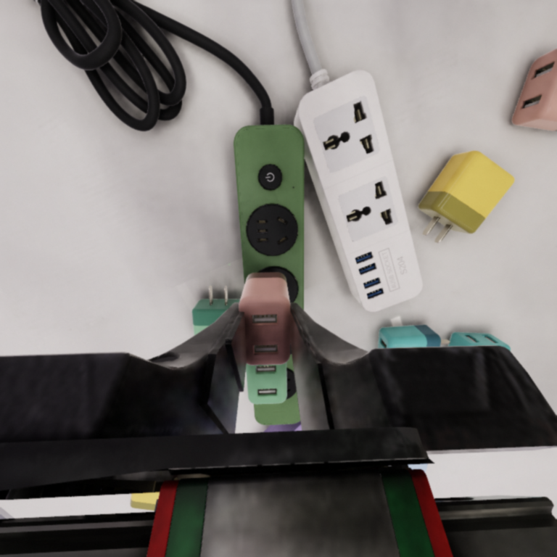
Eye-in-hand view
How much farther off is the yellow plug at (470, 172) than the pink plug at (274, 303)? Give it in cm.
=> My estimate is 4.7cm.
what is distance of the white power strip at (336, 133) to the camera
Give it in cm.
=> Somewhere near 15.9cm.
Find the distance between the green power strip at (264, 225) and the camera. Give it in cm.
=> About 17.6cm from the camera.
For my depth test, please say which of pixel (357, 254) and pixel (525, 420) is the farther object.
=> The more distant is pixel (357, 254).
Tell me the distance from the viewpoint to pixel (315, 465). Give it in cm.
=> Roughly 2.8cm.
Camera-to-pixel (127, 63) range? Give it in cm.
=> It's 15.9cm away.
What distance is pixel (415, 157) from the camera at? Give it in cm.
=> 19.3cm, roughly.
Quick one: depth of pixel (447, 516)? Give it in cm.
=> 3.0cm, roughly.
